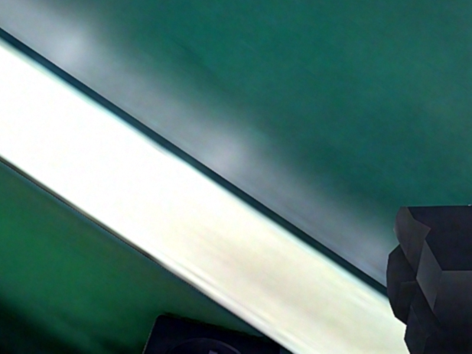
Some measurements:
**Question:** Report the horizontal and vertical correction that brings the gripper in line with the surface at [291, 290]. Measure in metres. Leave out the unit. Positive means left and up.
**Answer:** -0.053, -0.121

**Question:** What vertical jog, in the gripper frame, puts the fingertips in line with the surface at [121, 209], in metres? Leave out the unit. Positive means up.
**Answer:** -0.093

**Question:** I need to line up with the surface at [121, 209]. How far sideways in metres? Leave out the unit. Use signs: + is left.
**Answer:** +0.016

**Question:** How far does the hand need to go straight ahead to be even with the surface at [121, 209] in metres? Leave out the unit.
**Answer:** 0.146

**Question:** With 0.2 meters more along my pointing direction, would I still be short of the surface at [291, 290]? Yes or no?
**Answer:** no

